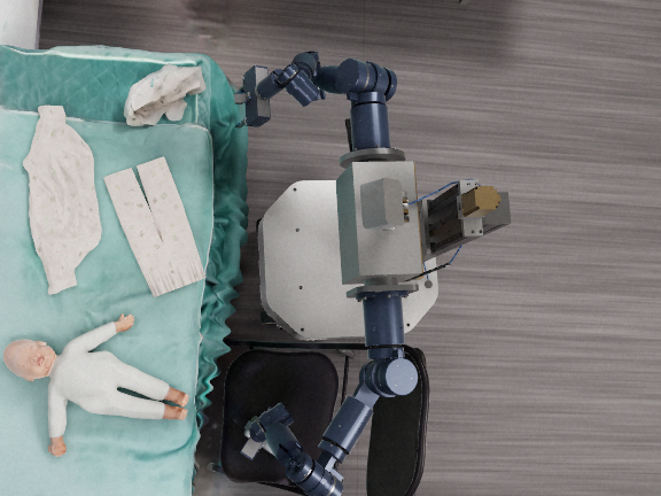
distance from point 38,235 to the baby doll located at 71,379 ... 1.4 ft
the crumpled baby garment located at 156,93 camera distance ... 7.8 ft
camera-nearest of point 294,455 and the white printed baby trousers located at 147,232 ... point 294,455
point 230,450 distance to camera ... 8.3 ft
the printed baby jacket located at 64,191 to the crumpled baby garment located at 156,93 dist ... 1.3 ft
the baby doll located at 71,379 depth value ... 7.1 ft
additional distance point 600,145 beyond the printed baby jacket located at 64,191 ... 3.7 ft
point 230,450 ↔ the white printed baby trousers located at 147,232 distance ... 2.4 ft
